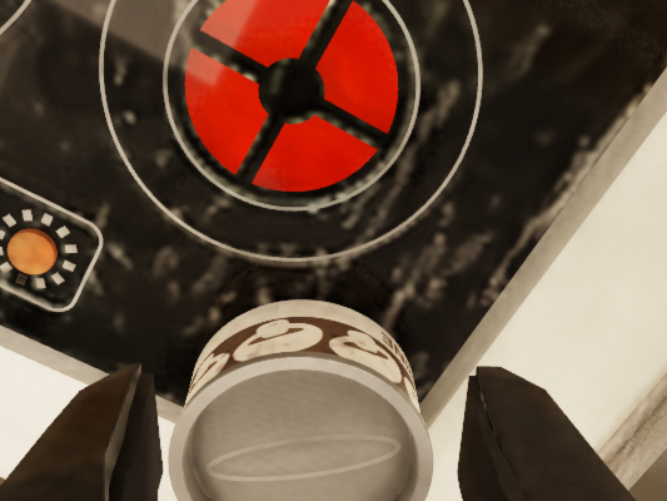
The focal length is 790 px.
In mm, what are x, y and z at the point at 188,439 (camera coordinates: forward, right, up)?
(198, -36, -47)

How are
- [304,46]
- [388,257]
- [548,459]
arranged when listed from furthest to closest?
[388,257] → [304,46] → [548,459]

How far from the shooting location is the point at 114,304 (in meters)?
0.21

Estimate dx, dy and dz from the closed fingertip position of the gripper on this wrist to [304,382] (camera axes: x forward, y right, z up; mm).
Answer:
(56, -3, -1)

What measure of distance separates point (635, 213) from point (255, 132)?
0.10 meters

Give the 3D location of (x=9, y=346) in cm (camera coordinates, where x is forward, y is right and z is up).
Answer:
(21.6, -8.9, -2.6)

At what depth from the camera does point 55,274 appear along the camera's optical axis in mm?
207

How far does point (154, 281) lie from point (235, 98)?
5.4 centimetres

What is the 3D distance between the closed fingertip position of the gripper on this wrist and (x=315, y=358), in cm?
4.5

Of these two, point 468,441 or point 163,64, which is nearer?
point 468,441

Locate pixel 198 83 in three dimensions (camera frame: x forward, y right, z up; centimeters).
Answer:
(18.7, -3.2, 4.0)

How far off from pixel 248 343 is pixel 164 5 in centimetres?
8.2

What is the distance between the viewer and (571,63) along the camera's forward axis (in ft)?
0.61

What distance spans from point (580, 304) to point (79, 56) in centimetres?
14.5

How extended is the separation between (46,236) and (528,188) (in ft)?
0.41

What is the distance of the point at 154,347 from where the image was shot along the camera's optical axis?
21.7 centimetres

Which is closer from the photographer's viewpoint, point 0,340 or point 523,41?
point 523,41

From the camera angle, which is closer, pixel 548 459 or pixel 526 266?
pixel 548 459

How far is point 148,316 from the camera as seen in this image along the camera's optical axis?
213 millimetres

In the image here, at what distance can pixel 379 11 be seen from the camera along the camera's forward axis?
182mm

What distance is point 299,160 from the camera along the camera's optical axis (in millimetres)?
196

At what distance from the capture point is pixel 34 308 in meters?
0.21

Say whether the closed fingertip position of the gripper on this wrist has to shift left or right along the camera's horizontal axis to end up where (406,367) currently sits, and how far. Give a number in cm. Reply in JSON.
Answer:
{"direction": "right", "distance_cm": 2.4}

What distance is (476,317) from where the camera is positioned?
21.5 cm

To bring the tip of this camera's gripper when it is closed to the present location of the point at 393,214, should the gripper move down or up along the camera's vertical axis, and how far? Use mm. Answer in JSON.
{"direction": "up", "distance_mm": 40}

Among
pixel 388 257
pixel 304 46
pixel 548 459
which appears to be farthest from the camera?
pixel 388 257
